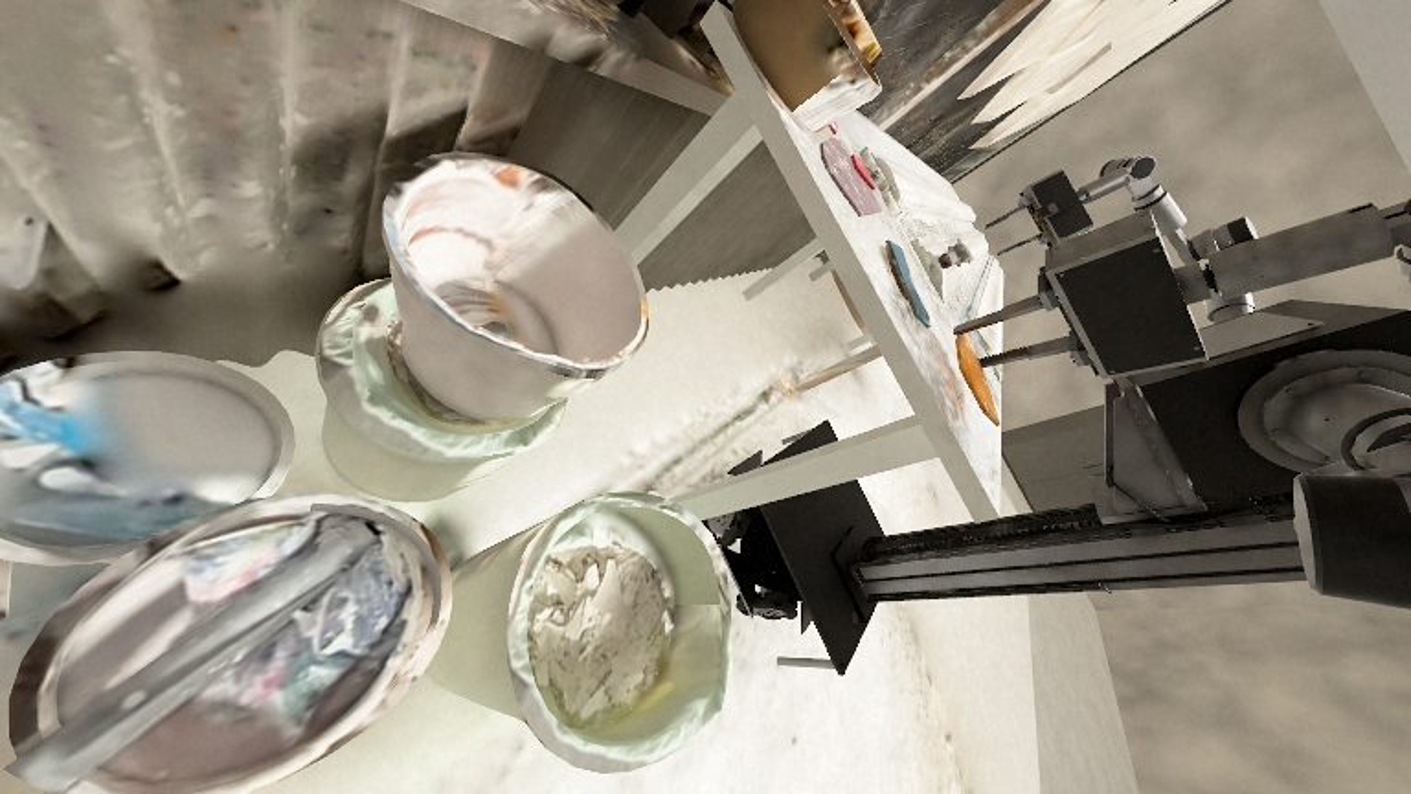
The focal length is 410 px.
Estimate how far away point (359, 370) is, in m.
0.496
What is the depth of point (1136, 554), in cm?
71.3
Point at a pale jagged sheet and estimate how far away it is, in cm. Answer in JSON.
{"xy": [1013, 61], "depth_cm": 109.9}
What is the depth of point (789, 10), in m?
0.403
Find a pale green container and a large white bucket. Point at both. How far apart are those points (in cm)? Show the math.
Pale green container: at (388, 407), depth ~ 50.2 cm
Large white bucket: at (469, 243), depth ~ 54.3 cm
Difference across the image ~ 22.7 cm
Depth difference = 54.3 - 50.2 = 4.1 cm
Total distance = sqrt(difference across the image**2 + depth difference**2) = sqrt(22.7**2 + 4.1**2) = 23.1 cm
